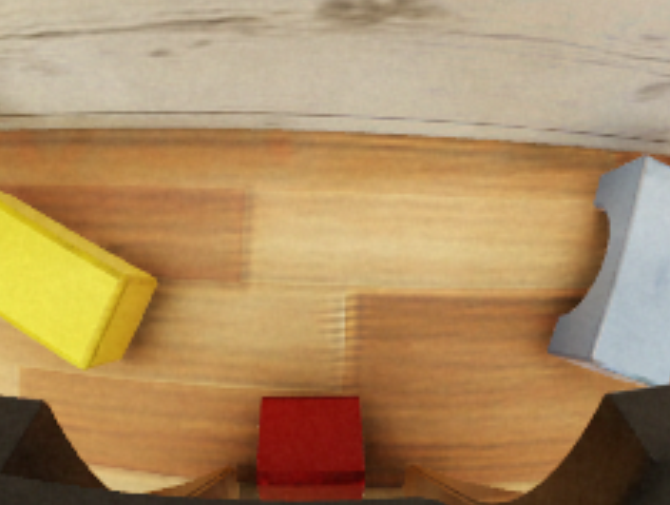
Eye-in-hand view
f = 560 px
The range from the camera to the yellow block at pixel x=58, y=283 is 13.0 cm.
Between the bridge block at pixel x=660, y=215 and pixel x=44, y=432, the one that comes first in depth is pixel x=44, y=432.
Relative to the camera, pixel x=27, y=497 sits at a depth of 3.8 cm.
